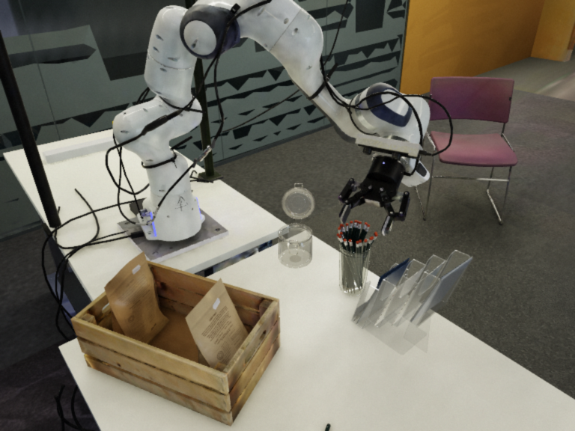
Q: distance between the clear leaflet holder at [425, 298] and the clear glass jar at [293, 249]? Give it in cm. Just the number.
43.8
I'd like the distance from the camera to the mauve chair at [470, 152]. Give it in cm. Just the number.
262.4
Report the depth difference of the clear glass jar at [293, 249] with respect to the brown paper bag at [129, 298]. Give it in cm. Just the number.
27.5
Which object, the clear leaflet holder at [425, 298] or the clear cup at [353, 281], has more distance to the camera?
clear cup
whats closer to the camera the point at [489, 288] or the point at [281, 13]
point at [281, 13]
